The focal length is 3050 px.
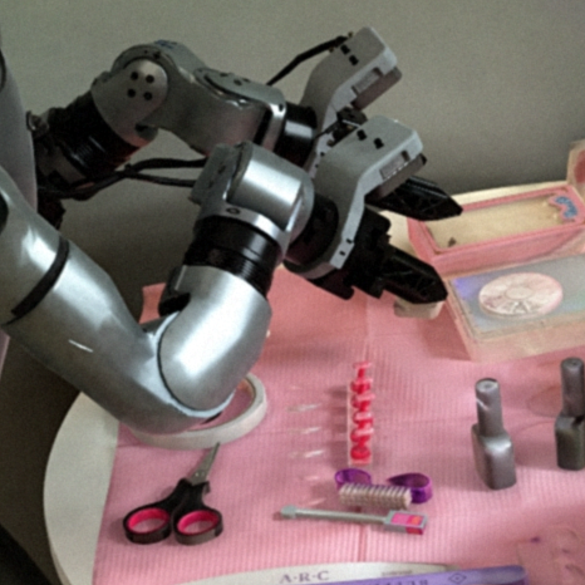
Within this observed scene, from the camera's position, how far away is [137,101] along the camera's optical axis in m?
2.115

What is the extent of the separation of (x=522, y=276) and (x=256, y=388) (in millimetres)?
209

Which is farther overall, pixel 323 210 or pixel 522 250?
pixel 522 250

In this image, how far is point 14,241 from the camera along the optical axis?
5.743 feet

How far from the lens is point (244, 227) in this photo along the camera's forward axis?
187.9 cm

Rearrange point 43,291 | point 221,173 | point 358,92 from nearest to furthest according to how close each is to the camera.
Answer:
point 43,291 → point 221,173 → point 358,92

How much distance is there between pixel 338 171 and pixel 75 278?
291mm

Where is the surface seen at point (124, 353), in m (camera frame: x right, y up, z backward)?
(-0.099, -0.036, -1.800)

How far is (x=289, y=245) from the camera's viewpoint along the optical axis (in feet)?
6.515

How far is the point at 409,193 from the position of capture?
2129 mm

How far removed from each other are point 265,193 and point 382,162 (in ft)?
0.425

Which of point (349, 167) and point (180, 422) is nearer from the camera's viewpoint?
point (180, 422)

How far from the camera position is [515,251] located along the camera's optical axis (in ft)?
7.094

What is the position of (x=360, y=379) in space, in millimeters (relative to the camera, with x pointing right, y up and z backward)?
(46, -59, -2050)

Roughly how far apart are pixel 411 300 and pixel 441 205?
12.5 centimetres

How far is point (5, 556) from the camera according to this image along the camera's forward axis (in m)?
2.168

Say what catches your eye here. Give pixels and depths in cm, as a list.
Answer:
- grey polish bottle (580,436): 195.4 cm
- pink box (551,224): 218.0 cm

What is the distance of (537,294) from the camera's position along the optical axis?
2.115 meters
